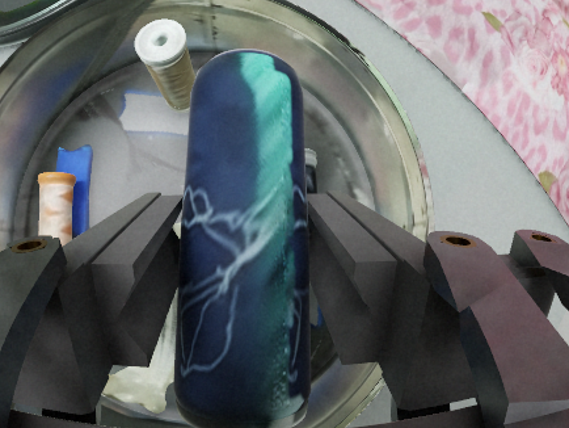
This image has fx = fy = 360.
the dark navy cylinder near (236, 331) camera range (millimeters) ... 81
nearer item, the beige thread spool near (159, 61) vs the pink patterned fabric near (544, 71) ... beige thread spool
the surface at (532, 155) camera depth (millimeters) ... 191
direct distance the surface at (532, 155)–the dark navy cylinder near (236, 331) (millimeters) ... 212
